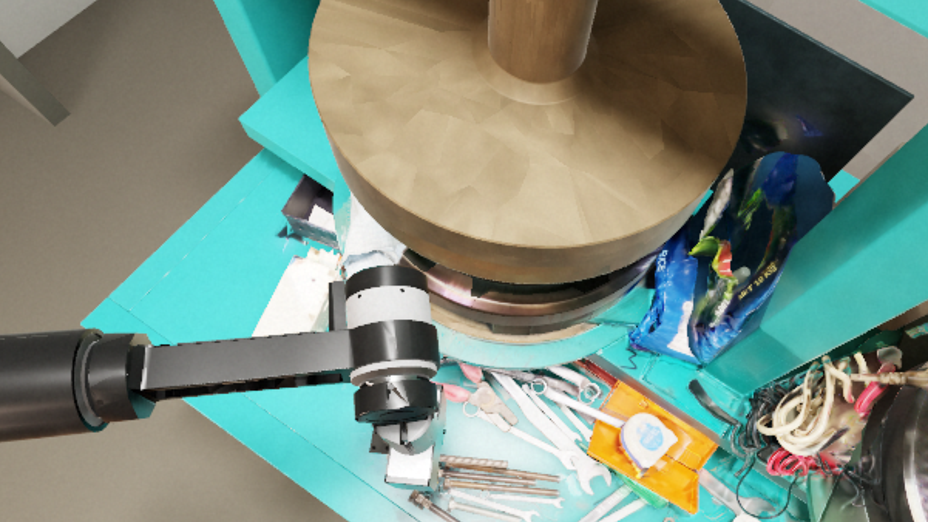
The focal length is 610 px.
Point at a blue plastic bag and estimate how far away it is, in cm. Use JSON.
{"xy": [720, 277], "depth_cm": 67.0}
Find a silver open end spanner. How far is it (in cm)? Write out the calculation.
Pixel: (547, 427)
Endpoints: (488, 371), (593, 477)
Apparent size = √((593 - 488)² + (477 - 371)²) = 149 px
Real size ≈ 20.4 cm
Depth = focal length × real size / apparent size = 610 × 20.4 / 149 = 83.5 cm
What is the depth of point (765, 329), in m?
0.61
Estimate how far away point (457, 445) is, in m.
0.83
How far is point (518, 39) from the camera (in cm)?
50.3
